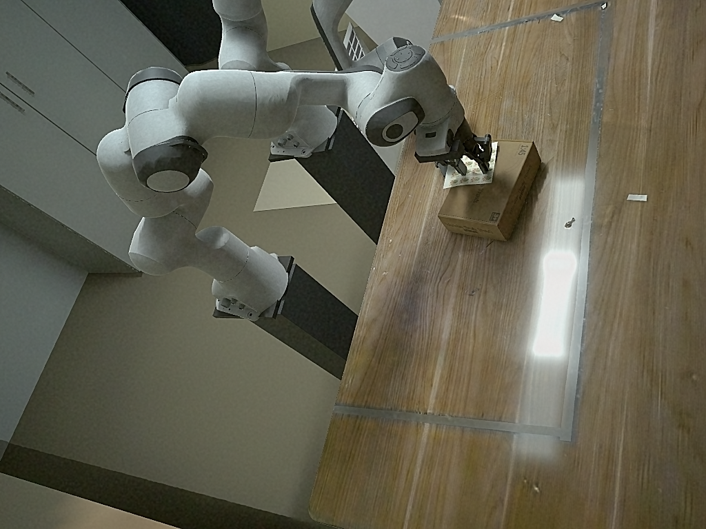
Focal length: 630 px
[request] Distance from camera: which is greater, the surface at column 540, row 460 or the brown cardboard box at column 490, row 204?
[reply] brown cardboard box at column 490, row 204
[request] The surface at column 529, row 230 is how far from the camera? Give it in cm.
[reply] 128.6
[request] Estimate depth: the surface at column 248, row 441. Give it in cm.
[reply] 250.1
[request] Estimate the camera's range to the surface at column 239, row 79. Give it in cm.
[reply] 98.7
